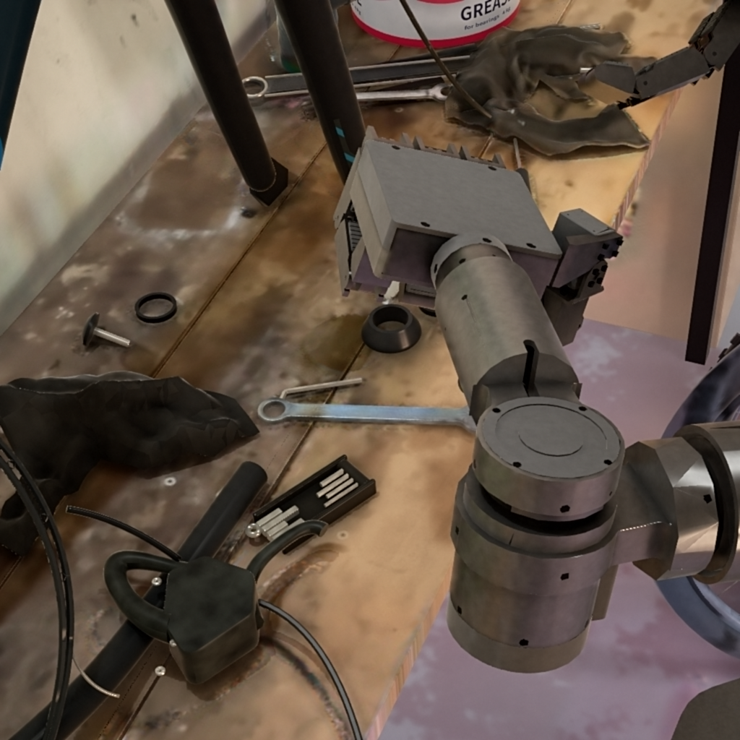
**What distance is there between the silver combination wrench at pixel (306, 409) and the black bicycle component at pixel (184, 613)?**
About 23 centimeters

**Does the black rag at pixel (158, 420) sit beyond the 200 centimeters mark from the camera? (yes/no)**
No

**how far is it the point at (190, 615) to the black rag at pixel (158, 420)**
About 20 centimeters

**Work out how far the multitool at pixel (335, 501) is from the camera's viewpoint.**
About 99 centimeters

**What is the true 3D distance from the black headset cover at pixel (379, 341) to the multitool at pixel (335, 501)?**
About 17 centimeters

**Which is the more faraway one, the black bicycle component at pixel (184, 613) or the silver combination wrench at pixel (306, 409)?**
The silver combination wrench

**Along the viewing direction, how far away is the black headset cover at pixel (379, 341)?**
About 110 centimeters

